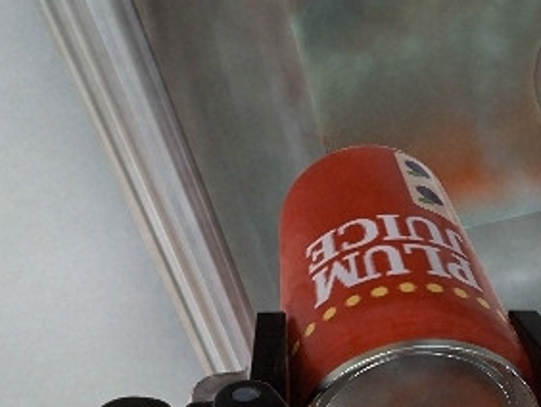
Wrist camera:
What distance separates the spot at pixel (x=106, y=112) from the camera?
I'd say 0.262 metres.
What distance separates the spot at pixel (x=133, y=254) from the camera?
I'd say 0.293 metres.
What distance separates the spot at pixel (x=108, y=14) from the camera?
I'd say 0.247 metres.
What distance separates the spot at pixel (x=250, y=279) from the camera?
I'd say 0.324 metres.
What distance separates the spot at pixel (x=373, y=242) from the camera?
I'd say 0.159 metres.
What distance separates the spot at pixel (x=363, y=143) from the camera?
I'd say 0.385 metres.
